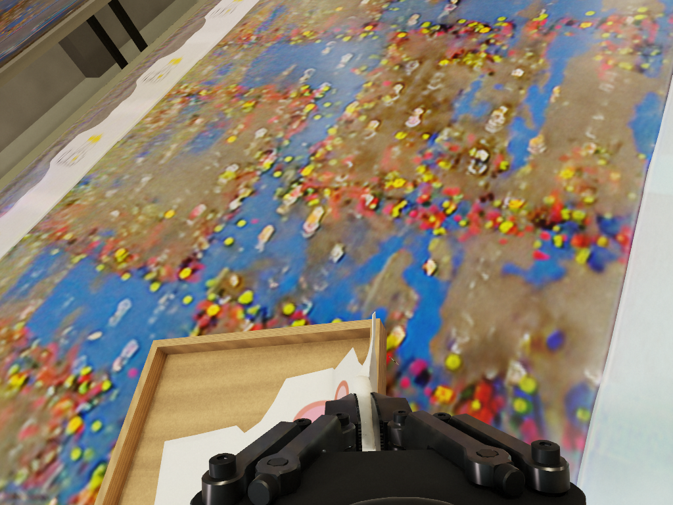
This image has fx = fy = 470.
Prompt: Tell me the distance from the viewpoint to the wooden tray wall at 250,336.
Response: 42.5 cm

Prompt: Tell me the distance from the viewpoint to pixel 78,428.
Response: 45.4 cm

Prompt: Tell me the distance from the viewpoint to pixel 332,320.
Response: 43.7 cm

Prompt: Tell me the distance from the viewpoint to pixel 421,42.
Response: 69.6 cm

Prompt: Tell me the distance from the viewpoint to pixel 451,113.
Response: 56.9 cm

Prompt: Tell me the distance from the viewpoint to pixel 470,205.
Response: 46.9 cm

